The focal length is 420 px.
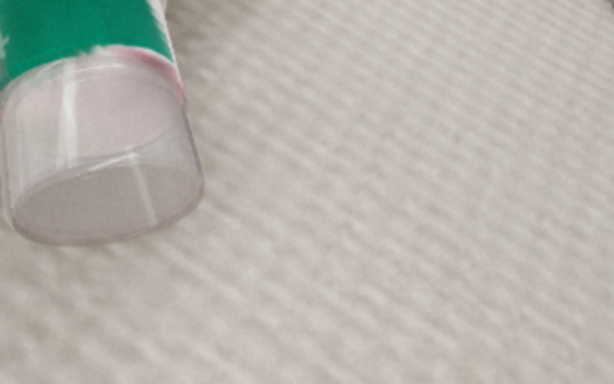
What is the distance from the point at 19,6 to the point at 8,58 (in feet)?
0.04

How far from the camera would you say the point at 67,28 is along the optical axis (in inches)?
3.11

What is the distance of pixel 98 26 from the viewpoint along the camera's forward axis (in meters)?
0.08

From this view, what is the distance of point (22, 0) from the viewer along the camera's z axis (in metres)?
0.08

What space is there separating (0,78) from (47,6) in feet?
0.06

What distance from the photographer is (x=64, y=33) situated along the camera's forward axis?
0.08m

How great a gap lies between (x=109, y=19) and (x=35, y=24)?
0.01m

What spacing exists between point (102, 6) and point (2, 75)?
0.03 metres

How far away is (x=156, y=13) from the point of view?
99 millimetres

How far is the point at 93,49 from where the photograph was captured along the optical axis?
80 millimetres

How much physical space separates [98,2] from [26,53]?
19 millimetres

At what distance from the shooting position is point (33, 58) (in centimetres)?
7.6

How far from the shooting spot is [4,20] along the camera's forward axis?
8.1cm

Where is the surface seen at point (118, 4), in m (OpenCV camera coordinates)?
(-0.042, -0.042, 0.087)

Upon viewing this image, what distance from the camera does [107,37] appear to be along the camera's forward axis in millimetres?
82

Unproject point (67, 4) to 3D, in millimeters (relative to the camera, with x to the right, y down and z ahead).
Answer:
(-50, -39, 81)

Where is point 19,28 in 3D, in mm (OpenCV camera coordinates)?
(-59, -34, 79)
